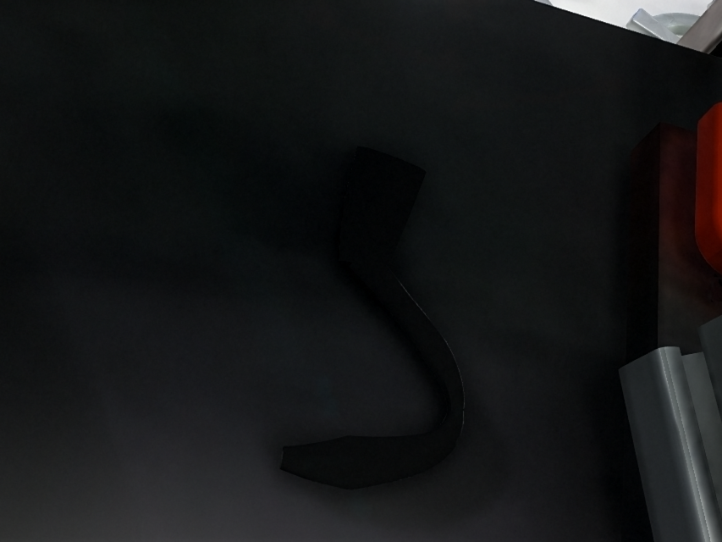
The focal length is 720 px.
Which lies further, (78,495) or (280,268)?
(280,268)

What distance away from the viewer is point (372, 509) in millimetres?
126

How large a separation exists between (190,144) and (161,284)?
0.032 meters

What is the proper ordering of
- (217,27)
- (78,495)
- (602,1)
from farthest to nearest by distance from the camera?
(602,1), (217,27), (78,495)

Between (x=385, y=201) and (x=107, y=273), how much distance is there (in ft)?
0.187

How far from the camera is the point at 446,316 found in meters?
0.145

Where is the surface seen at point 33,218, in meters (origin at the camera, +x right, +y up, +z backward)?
(-0.062, 0.010, -0.136)

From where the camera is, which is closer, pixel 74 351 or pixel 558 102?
pixel 74 351

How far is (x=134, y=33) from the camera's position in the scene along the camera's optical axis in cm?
15.8

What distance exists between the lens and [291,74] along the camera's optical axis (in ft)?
0.531

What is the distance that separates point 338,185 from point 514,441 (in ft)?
0.205

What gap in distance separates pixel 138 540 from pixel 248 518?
0.018 metres

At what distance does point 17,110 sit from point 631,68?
5.71 inches

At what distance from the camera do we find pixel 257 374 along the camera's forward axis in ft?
0.434

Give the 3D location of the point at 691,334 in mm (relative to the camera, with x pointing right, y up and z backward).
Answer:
(64, -12, -141)

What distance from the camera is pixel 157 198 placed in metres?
0.143

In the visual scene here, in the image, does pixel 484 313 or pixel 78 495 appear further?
pixel 484 313

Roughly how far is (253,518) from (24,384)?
0.150 feet

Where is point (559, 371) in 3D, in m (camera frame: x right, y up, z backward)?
(0.040, -0.020, -0.145)

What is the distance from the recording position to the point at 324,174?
0.153 meters

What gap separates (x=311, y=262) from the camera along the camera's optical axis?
0.144 m

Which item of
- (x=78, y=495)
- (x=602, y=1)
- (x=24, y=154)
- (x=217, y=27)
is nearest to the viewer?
(x=78, y=495)

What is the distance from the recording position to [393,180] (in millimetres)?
152
